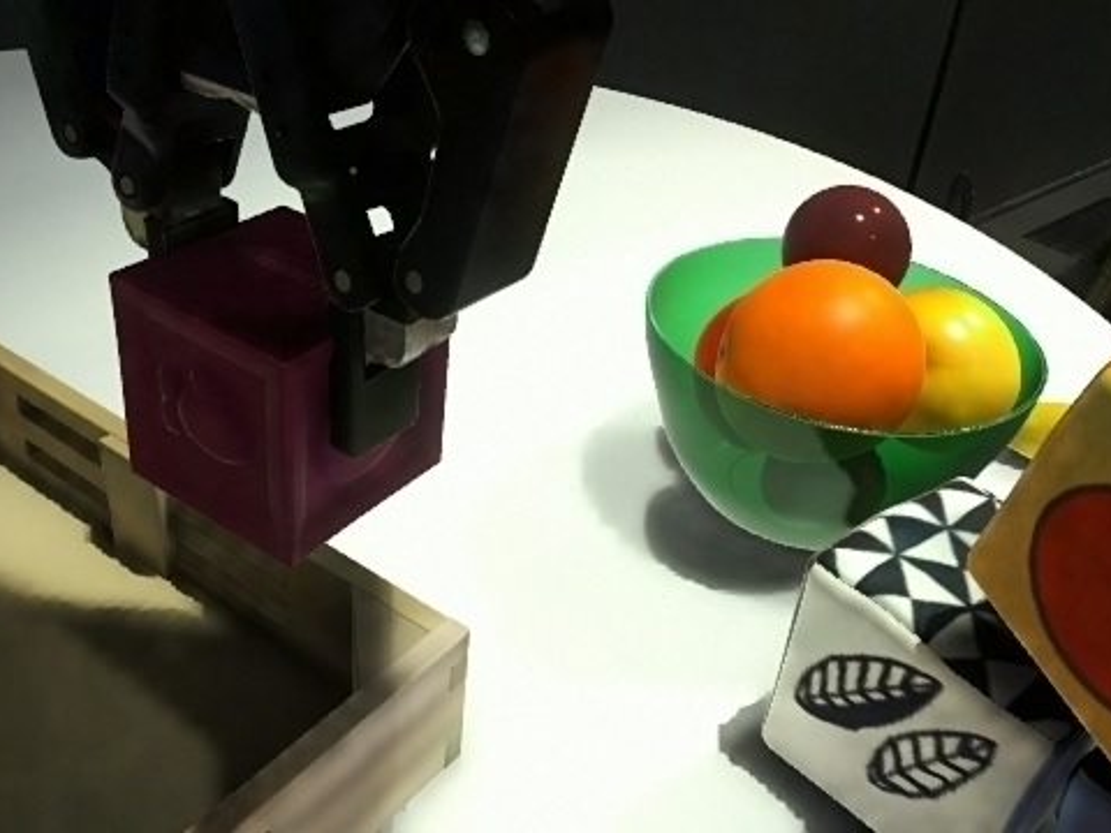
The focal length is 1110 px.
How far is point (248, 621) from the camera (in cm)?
37.8
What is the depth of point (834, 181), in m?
0.794
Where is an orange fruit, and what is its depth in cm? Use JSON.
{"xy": [802, 315], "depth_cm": 36.5}
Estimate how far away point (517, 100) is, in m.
0.170
